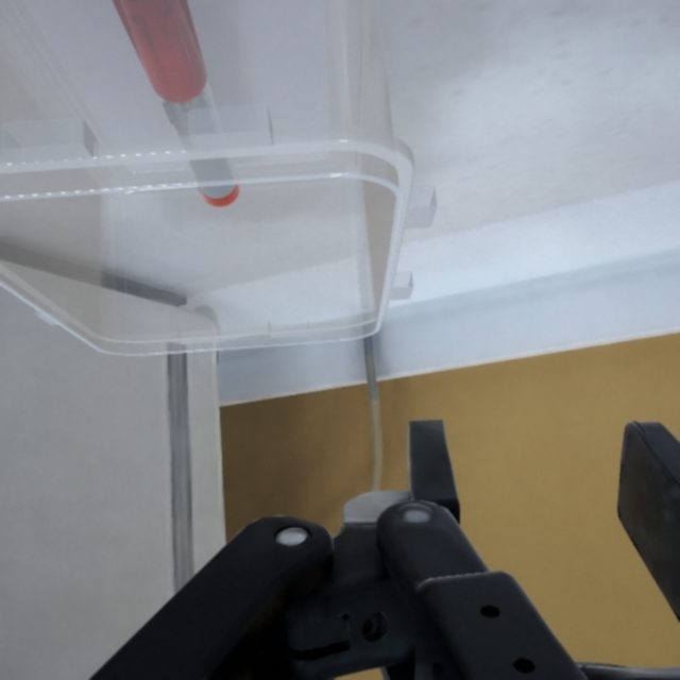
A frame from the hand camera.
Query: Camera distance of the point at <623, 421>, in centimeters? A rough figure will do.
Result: The depth is 55 centimeters.
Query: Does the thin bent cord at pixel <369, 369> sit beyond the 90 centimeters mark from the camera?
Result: nope
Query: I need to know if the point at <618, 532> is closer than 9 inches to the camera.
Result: nope
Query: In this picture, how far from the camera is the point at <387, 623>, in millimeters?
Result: Estimated at 117 millimeters.
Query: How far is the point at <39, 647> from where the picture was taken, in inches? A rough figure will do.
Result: Roughly 15 inches from the viewpoint.
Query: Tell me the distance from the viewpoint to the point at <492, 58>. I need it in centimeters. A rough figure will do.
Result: Somewhere near 28 centimeters.
